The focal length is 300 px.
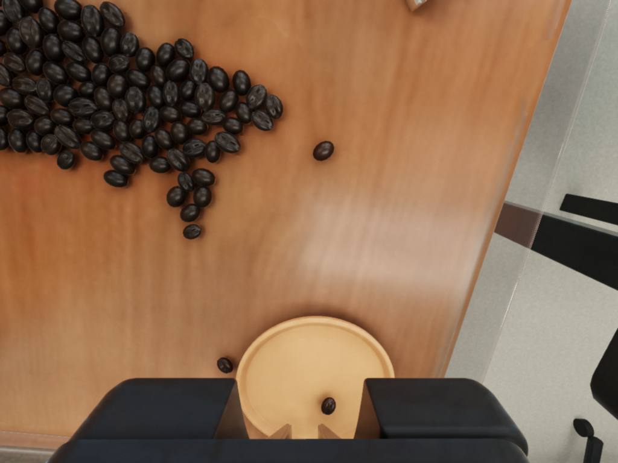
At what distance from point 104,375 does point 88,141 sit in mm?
120

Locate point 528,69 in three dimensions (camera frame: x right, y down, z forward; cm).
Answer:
(8.8, -6.5, 12.0)

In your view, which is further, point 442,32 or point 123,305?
point 123,305

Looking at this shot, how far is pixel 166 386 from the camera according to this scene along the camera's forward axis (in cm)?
4.7

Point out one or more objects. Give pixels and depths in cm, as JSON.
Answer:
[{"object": "bean", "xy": [121, 180], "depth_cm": 12.7}]

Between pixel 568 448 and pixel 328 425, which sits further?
pixel 568 448

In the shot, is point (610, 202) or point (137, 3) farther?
point (610, 202)

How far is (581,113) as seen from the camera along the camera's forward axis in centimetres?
80.2

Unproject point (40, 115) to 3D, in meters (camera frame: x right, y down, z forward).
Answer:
(-0.108, -0.047, 0.120)

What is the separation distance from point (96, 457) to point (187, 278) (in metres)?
0.11

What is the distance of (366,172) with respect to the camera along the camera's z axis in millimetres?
131

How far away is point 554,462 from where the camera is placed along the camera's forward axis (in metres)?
1.16

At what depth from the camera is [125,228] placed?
13.7 cm

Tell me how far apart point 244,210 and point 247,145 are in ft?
0.09

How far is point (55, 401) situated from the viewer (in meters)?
0.16

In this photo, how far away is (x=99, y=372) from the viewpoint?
15.9 cm

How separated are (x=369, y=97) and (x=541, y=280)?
1.10 meters

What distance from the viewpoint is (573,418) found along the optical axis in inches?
43.10
